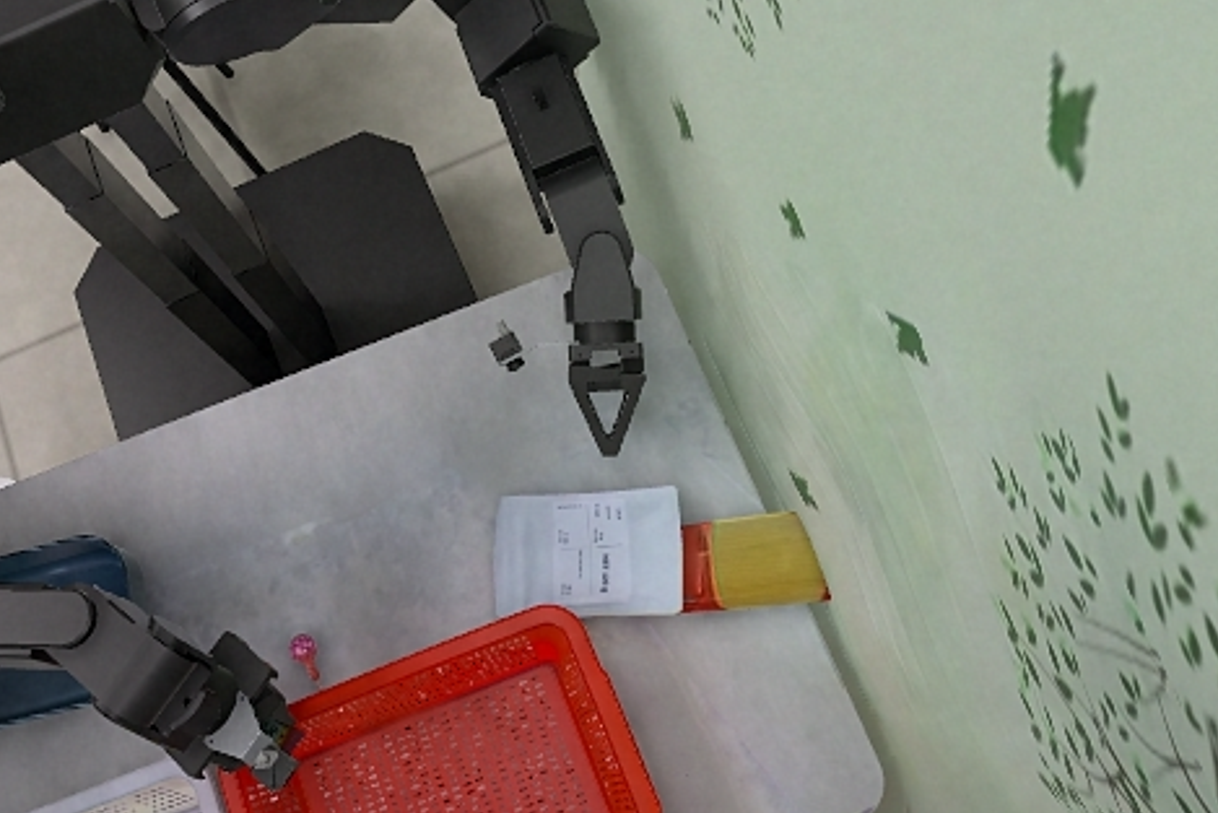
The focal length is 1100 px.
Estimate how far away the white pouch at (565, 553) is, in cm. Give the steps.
Physical size ≈ 18.3 cm
Edges: (493, 556), (682, 550)
Size in the image = √((682 - 493)² + (556 - 550)²) = 189 px
Distance from the camera = focal length · physical size / size in the image = 1100 · 18.3 / 189 = 106.5 cm
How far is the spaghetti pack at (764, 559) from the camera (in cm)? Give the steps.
Physical size ≈ 12.3 cm
Edges: (683, 567), (816, 555)
Size in the image = √((816 - 683)² + (567 - 555)²) = 134 px
Distance from the camera = focal length · physical size / size in the image = 1100 · 12.3 / 134 = 101.0 cm
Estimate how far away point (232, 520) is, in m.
1.14
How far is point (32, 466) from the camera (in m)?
2.01
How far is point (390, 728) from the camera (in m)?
1.06
